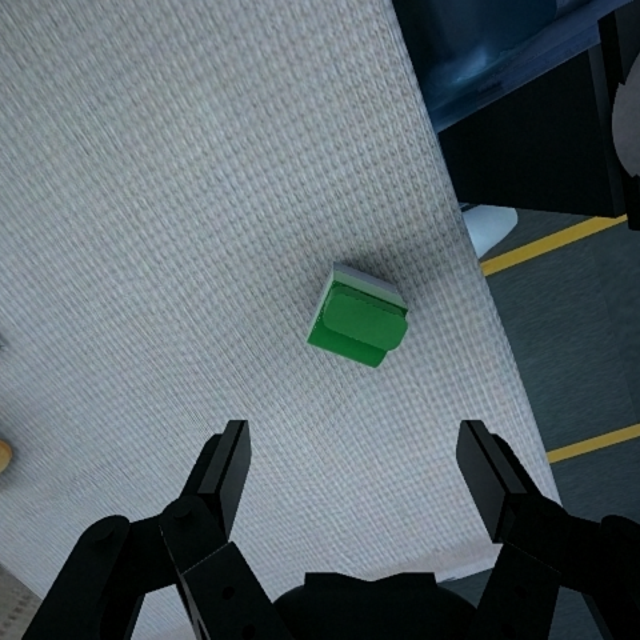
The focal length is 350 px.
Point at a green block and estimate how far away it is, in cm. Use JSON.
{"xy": [380, 327], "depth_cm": 24.9}
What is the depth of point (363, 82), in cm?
27.6
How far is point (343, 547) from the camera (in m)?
0.465
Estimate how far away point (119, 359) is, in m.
0.370
